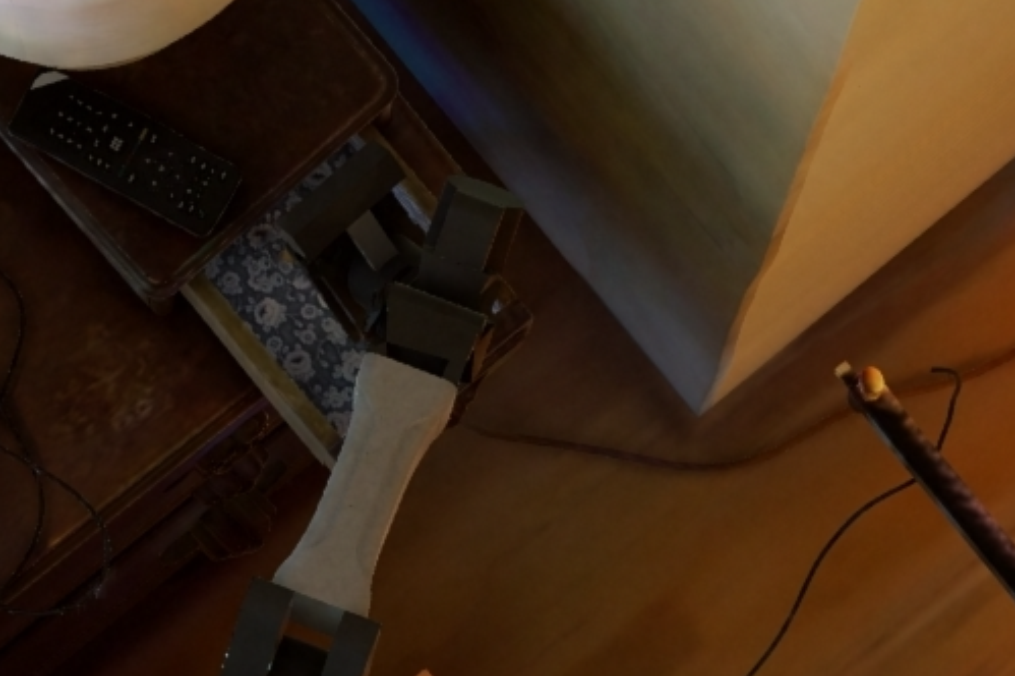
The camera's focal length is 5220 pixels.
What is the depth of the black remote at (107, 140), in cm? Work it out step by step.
Physical size ~ 16.1 cm
Edges: (24, 95), (225, 205)
Size in the image = sqrt((225 - 24)**2 + (205 - 95)**2) = 229 px
Distance from the camera = focal length * physical size / size in the image = 5220 * 16.1 / 229 = 367.0 cm
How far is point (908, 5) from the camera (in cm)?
335.3
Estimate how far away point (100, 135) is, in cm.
366.9
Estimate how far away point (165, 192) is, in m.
3.666
